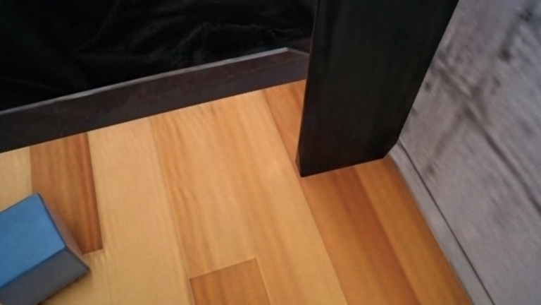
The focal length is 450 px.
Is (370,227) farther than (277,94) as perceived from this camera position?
No

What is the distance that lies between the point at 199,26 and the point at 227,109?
0.164 meters

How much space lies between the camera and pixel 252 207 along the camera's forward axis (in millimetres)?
206

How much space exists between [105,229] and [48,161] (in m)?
0.049

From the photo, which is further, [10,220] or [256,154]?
[256,154]

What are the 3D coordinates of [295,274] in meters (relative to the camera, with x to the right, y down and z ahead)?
(0.010, 0.051, 0.189)

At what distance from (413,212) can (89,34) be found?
26.7 cm

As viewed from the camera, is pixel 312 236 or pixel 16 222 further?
pixel 312 236

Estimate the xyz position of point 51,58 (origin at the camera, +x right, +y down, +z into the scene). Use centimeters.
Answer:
(-16.1, -6.9, 33.5)

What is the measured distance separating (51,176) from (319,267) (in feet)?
0.432

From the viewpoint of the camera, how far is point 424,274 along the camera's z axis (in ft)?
0.622

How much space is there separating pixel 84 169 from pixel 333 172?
0.389 feet

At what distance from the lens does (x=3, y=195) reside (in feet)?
0.685

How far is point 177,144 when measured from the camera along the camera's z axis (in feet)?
0.733

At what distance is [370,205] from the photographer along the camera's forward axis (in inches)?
8.12

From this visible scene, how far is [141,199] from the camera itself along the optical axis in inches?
8.18

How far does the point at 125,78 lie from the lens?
38.1 cm

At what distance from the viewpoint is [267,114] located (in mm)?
233

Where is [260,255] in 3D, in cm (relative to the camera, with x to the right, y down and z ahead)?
(-0.4, 4.4, 19.4)

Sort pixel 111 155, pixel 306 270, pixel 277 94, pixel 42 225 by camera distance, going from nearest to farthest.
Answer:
pixel 42 225, pixel 306 270, pixel 111 155, pixel 277 94

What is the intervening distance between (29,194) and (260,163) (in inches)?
4.23

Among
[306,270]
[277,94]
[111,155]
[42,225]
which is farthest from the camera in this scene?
[277,94]

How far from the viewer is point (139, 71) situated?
0.383 meters
